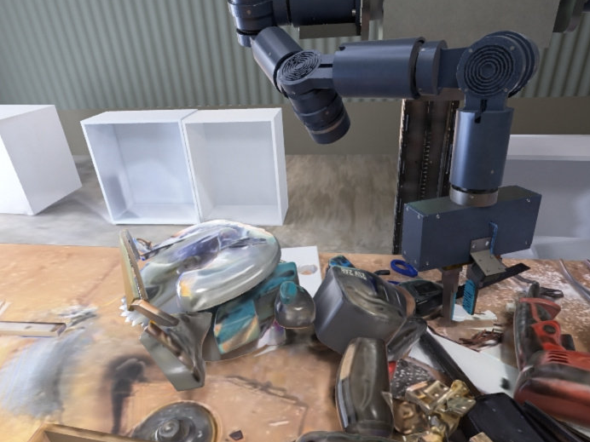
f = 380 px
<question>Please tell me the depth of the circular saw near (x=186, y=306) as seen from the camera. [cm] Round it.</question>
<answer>Approximately 38 centimeters</answer>
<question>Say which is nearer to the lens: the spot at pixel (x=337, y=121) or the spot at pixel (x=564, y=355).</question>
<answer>The spot at pixel (x=564, y=355)</answer>
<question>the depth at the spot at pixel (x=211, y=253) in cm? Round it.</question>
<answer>Approximately 48 centimeters</answer>
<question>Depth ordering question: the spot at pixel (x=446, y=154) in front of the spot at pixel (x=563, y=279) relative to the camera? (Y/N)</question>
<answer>N</answer>
